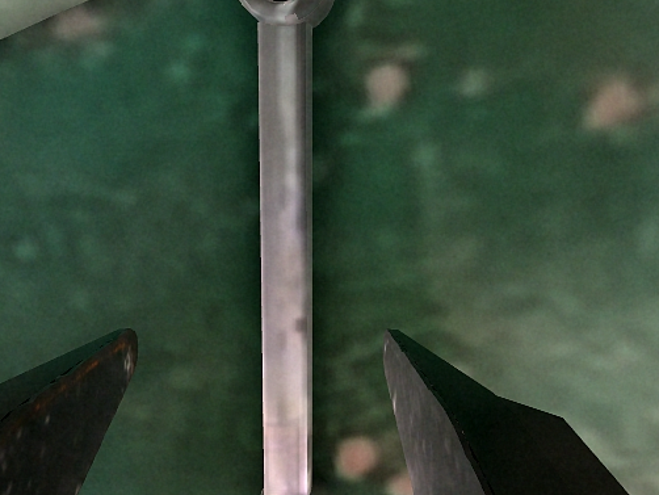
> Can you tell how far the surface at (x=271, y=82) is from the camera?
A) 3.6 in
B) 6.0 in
A) 3.6 in
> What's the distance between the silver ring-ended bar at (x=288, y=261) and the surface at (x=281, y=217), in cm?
1.0 cm
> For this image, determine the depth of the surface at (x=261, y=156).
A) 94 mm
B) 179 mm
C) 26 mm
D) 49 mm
A) 94 mm
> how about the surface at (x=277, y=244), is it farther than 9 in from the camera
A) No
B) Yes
A) No
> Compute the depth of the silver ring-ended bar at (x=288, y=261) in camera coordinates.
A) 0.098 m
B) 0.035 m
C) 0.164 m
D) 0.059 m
A) 0.098 m
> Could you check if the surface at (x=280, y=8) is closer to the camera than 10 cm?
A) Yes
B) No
A) Yes
